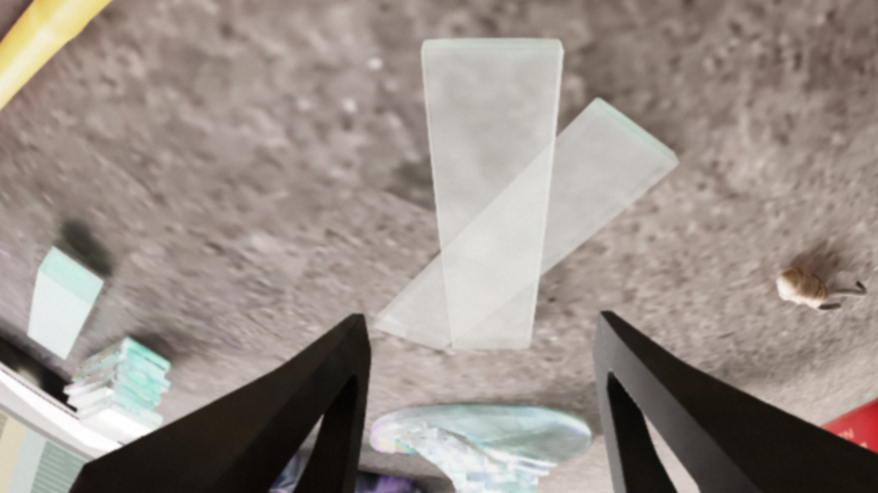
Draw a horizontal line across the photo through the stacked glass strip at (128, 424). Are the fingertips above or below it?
above

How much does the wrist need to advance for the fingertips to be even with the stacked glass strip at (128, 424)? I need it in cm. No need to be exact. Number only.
4

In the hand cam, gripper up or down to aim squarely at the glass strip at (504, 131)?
up

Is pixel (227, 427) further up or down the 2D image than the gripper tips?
down

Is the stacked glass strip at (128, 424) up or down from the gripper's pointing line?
down

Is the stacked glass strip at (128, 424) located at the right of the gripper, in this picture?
nope

